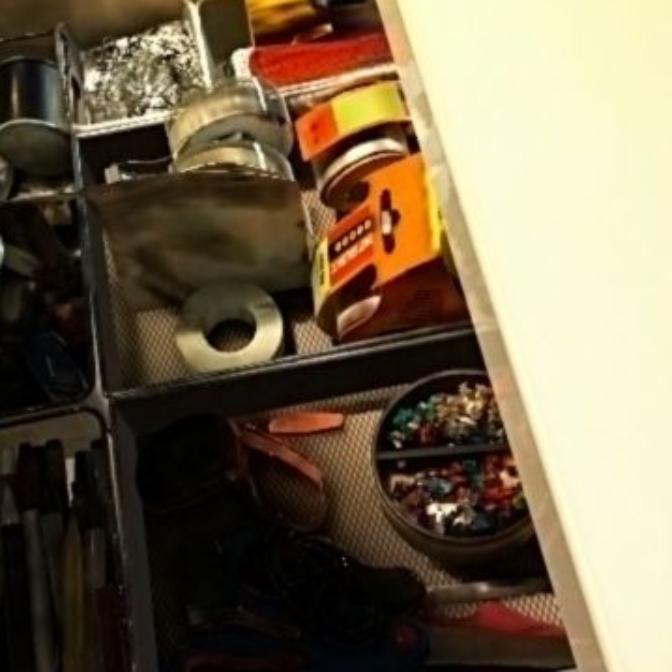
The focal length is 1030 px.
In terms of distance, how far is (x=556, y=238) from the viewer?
0.31 m

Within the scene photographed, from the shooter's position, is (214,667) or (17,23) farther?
(17,23)

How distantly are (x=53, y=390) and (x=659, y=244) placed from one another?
11.47 inches

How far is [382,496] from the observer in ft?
1.45

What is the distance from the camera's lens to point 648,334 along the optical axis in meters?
0.30

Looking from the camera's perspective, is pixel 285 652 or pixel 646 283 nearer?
pixel 646 283

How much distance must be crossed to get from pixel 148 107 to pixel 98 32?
2.33 inches

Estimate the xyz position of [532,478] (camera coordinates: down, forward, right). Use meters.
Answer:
(0.041, 0.297, 0.056)

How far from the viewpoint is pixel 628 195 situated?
1.041 feet

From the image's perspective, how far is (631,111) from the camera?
0.33m

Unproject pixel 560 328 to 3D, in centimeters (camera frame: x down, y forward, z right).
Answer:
(-0.2, 29.9, 6.5)

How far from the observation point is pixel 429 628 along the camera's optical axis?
445mm

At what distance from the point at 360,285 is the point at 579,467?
0.21 meters

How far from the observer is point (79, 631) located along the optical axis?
0.43 m

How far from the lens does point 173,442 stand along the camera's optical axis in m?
0.46

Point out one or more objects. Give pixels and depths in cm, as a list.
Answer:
- scissors (444, 642): 44.2 cm

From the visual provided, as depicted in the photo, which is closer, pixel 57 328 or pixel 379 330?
pixel 379 330

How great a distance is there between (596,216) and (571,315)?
0.04 meters
